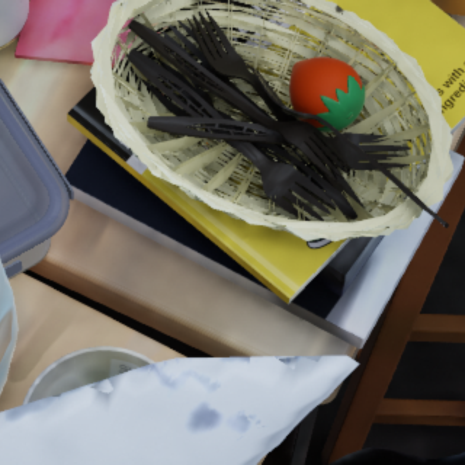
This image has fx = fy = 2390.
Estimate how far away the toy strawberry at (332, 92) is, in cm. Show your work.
Physical span ≈ 5.1 cm
Endpoints: (290, 72), (362, 106)
Apparent span = √((362 − 290)² + (106 − 72)²) = 80 px
Depth = focal length × physical span / apparent span = 2390 × 5.1 / 80 = 152.4 cm
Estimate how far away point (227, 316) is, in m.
1.550
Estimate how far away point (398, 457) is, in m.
1.754
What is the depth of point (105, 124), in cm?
152.2
